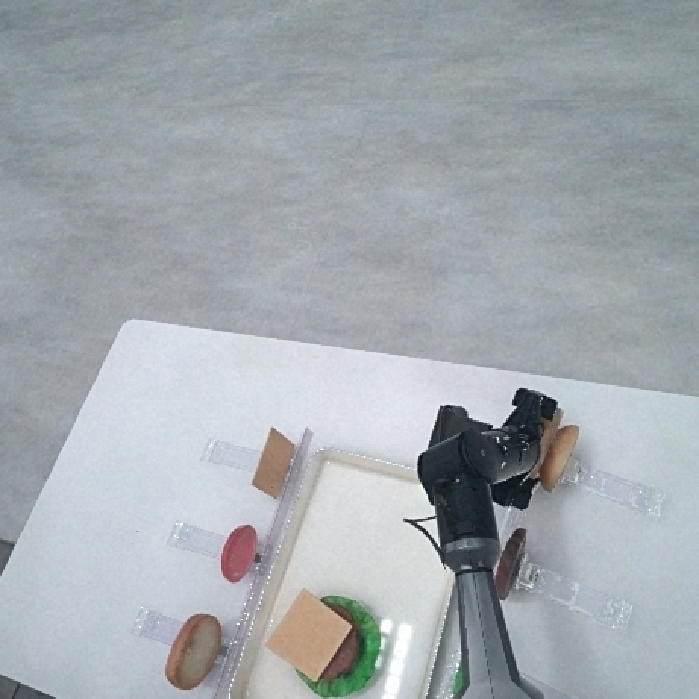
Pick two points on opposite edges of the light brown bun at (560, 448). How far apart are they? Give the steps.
Actual size ≈ 8.6 cm
Opposite edges: (542, 485), (573, 424)
Apparent size = √((573 − 542)² + (485 − 424)²) = 68 px
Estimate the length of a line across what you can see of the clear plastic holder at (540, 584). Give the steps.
Actual size ≈ 14.1 cm
Opposite edges: (518, 570), (630, 618)
Apparent size = √((630 − 518)² + (618 − 570)²) = 122 px
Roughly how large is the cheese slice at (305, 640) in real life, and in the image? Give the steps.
Actual size ≈ 8.2 cm
Opposite edges: (290, 663), (328, 606)
Apparent size = √((328 − 290)² + (663 − 606)²) = 69 px
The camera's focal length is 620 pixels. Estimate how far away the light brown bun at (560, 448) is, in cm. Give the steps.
Distance from the camera = focal length × actual size ÷ apparent size = 620 × 8.6 ÷ 68 = 78.4 cm
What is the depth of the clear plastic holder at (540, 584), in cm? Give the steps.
Distance from the camera = focal length × actual size ÷ apparent size = 620 × 14.1 ÷ 122 = 71.7 cm
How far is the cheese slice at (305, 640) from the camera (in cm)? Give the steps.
Distance from the camera = focal length × actual size ÷ apparent size = 620 × 8.2 ÷ 69 = 73.7 cm
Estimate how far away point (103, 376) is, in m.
1.132
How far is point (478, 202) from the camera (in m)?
2.033
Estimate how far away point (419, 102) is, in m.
2.317
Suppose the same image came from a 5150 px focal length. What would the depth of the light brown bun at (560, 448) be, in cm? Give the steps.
Distance from the camera = focal length × actual size ÷ apparent size = 5150 × 8.6 ÷ 68 = 651.3 cm
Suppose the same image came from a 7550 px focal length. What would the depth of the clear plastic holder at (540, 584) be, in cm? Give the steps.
Distance from the camera = focal length × actual size ÷ apparent size = 7550 × 14.1 ÷ 122 = 872.6 cm
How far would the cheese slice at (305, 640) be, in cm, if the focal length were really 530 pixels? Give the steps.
Distance from the camera = focal length × actual size ÷ apparent size = 530 × 8.2 ÷ 69 = 63.0 cm
